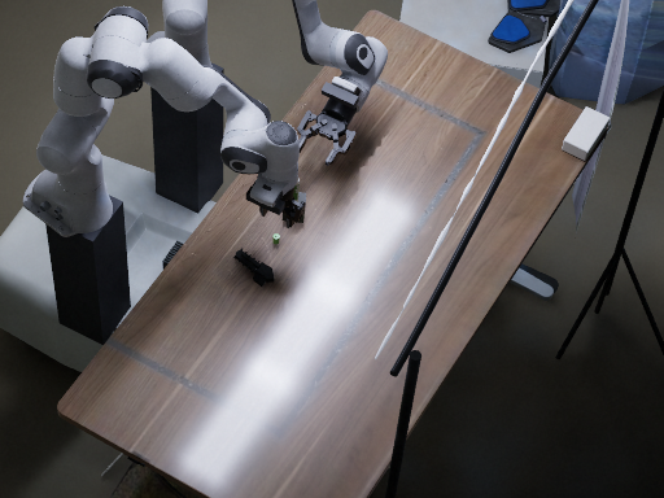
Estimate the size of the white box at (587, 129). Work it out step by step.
Actual size ~ 14.0 cm
Endpoints: (571, 155), (599, 112)
Size in pixels = sqrt((599 - 571)**2 + (155 - 112)**2) = 51 px
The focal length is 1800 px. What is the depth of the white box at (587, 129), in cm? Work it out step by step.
Distance = focal length * actual size / size in pixels = 1800 * 14.0 / 51 = 494.1 cm
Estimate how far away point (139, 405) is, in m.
4.178
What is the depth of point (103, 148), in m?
5.651
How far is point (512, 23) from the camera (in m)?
5.608
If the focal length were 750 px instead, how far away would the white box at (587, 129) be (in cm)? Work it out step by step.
Distance = focal length * actual size / size in pixels = 750 * 14.0 / 51 = 205.9 cm
